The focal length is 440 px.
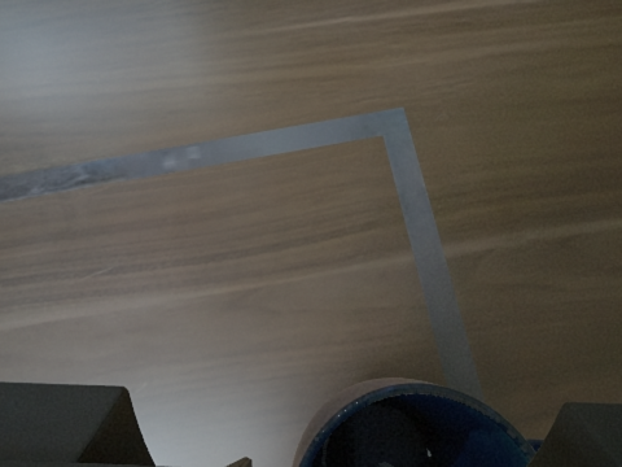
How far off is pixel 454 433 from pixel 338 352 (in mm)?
72

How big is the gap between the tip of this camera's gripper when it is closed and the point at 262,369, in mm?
101

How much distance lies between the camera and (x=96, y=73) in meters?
0.297

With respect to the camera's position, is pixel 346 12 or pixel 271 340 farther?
pixel 346 12

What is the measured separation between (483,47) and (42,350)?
1.111ft

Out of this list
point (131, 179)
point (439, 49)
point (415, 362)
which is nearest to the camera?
point (415, 362)

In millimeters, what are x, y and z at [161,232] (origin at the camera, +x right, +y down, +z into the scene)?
(-91, 0, 267)

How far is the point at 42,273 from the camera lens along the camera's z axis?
0.848ft

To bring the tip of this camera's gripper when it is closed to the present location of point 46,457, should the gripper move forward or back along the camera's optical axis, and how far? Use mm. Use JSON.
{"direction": "back", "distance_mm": 108}

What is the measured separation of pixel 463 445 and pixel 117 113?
277 millimetres

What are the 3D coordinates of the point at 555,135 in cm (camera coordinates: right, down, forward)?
(15.7, -6.3, 28.9)

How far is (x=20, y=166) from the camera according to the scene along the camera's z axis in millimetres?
277

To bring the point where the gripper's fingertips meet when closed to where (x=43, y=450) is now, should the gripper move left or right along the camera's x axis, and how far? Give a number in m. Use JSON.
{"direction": "left", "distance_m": 0.027}

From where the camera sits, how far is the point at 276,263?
26.2cm

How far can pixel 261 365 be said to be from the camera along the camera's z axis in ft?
0.808

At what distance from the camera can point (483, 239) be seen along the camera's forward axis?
269mm

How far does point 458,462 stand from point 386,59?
245mm

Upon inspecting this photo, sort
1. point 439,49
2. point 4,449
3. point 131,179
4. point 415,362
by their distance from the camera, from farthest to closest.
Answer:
point 439,49
point 131,179
point 415,362
point 4,449

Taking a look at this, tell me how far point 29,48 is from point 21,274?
160mm

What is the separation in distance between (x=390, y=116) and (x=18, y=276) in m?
0.250

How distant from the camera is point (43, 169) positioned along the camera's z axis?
27.7 centimetres

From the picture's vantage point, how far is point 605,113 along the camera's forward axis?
29.4 centimetres

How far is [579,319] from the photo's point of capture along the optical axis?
25.7 centimetres

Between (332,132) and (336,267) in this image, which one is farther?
(332,132)

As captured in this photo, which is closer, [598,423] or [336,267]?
[598,423]

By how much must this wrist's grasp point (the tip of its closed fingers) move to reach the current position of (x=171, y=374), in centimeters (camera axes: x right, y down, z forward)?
(-7.9, -0.2, 9.5)

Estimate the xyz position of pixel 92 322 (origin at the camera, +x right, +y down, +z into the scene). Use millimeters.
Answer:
(-126, 51, 251)
